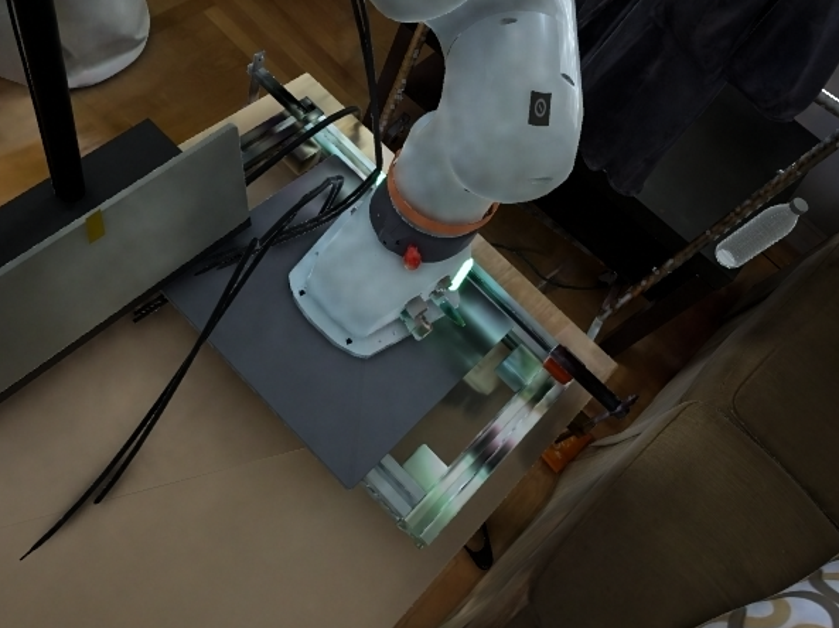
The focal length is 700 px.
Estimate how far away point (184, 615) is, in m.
0.701
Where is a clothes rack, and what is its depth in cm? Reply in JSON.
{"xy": [757, 200], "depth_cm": 125.4}
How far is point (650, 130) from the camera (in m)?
1.128
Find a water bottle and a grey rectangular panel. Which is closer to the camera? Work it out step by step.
Water bottle: pixel (751, 235), depth ≈ 135.1 cm
Grey rectangular panel: pixel (91, 259), depth ≈ 66.0 cm
Comparison: 66.0 < 135.1
Closer to the camera: grey rectangular panel
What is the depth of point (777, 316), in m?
1.426
